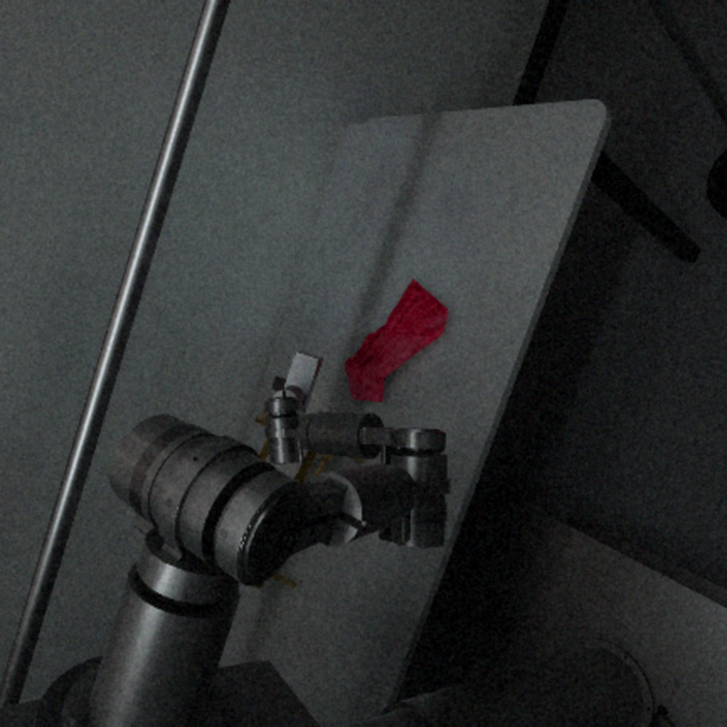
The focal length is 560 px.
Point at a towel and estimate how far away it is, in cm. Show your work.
Location: (416, 327)
Edges: (353, 397), (434, 298)
Span in pixels = √((434 - 353)² + (397 - 298)²) = 128 px
True span ≈ 31.1 cm
Depth = focal length · true span / span in pixels = 560 · 31.1 / 128 = 136.1 cm
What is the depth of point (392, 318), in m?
1.32
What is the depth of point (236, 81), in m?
1.44
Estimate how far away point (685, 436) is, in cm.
150.2
